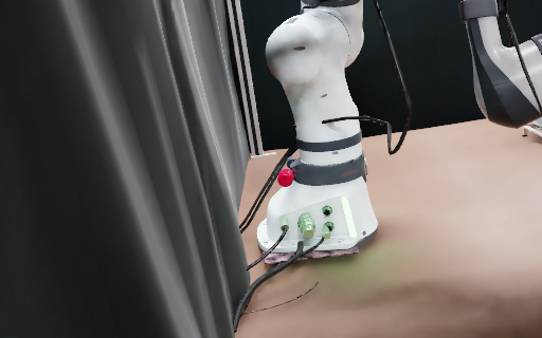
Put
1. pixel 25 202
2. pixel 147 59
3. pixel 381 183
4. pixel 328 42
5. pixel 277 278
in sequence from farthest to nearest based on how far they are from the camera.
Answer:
pixel 381 183 → pixel 277 278 → pixel 328 42 → pixel 147 59 → pixel 25 202

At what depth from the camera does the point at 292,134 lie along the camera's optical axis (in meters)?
1.569

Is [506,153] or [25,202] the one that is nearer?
[25,202]

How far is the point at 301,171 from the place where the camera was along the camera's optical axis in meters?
0.905

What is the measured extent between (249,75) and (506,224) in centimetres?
81.0

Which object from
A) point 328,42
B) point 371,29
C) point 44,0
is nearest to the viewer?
point 44,0

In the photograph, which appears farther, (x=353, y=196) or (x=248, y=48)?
(x=248, y=48)

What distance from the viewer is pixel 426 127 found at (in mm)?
1573

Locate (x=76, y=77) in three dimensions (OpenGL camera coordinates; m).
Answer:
(-0.121, 0.057, -0.323)

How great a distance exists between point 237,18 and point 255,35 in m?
0.105

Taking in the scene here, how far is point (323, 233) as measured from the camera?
2.847 feet

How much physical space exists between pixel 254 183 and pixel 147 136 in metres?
0.855

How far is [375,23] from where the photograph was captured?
4.840 ft

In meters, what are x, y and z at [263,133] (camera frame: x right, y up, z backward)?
(-0.024, 0.108, -1.581)

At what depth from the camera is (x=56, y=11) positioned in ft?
1.035

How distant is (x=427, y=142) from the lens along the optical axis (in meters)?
1.440

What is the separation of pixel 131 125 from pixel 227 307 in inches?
12.73

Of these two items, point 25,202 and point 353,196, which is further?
point 353,196

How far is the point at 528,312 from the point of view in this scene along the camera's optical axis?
675 mm

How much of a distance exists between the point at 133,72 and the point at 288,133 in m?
1.118

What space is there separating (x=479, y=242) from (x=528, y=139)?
1.945 feet

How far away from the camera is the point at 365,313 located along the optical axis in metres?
0.725

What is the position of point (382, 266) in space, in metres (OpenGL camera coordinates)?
(0.181, -0.158, -0.838)
